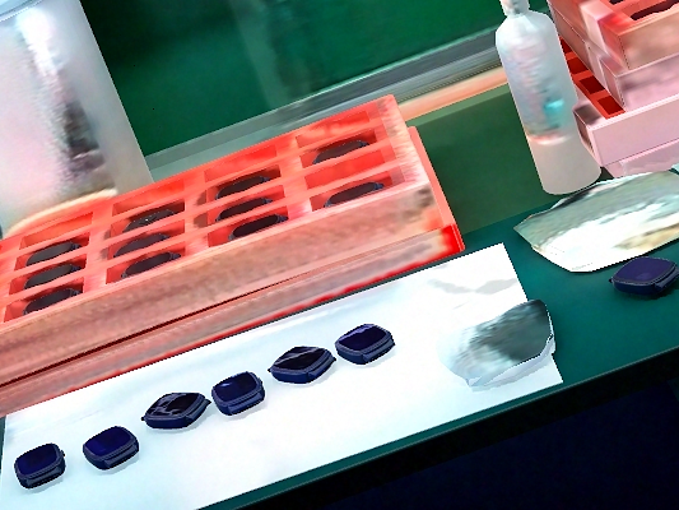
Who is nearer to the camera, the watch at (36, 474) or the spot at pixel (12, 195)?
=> watch at (36, 474)
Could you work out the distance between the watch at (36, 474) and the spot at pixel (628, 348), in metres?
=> 0.51
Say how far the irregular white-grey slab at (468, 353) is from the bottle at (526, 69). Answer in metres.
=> 0.36
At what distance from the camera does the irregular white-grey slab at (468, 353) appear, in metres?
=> 1.77
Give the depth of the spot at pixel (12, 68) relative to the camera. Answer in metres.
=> 2.22
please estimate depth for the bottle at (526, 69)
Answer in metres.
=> 2.01
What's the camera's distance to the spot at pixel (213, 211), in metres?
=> 2.10
